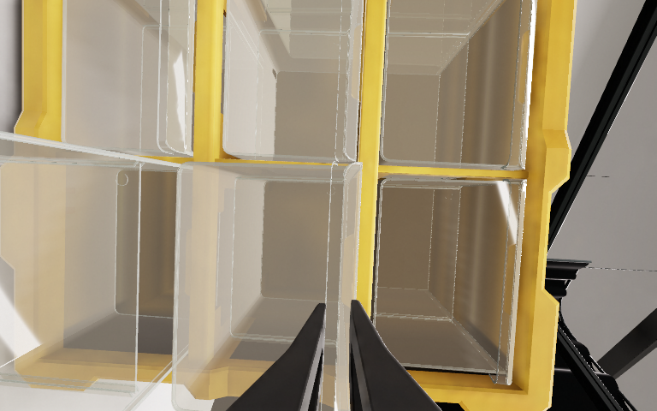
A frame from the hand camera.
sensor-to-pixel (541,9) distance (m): 0.15
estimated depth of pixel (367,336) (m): 0.08
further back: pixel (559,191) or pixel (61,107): pixel (559,191)
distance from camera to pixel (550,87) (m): 0.15
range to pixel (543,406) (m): 0.15
